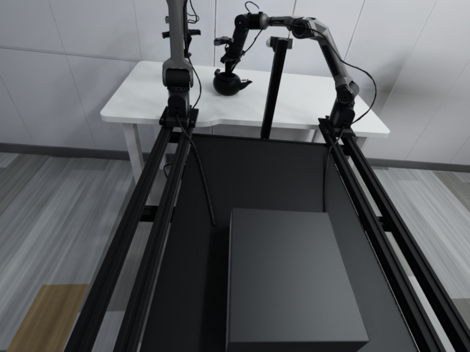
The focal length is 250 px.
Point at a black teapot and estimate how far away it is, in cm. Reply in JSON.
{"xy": [232, 84], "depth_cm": 115.1}
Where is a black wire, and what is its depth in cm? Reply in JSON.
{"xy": [206, 189], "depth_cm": 70.7}
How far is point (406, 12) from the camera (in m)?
1.438
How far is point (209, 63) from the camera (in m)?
1.466
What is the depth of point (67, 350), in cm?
39.2
